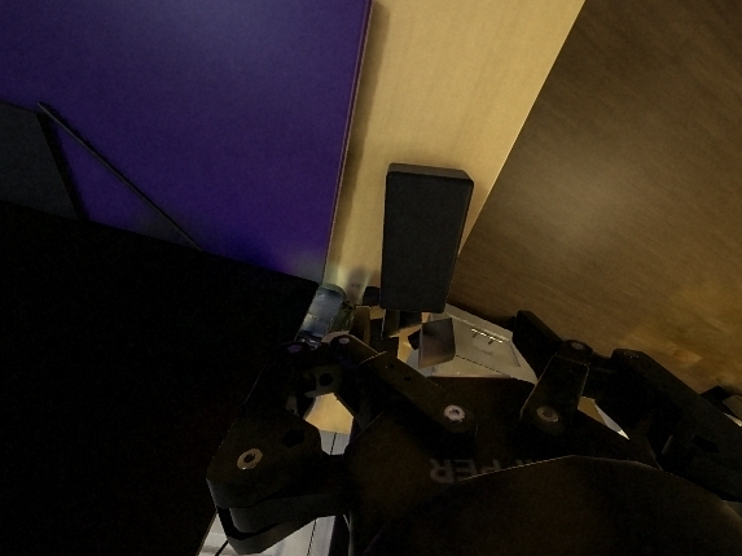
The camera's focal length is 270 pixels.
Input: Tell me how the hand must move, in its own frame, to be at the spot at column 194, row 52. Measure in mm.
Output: left 172 millimetres, up 164 millimetres, forward 100 millimetres
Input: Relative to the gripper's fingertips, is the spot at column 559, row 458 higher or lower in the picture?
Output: lower
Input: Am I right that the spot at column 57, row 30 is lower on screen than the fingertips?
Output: no
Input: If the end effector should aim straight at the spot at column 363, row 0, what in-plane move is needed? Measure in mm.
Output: left 48 millimetres, up 189 millimetres
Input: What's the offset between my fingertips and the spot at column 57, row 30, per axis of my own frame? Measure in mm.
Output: left 264 millimetres, up 176 millimetres, forward 100 millimetres
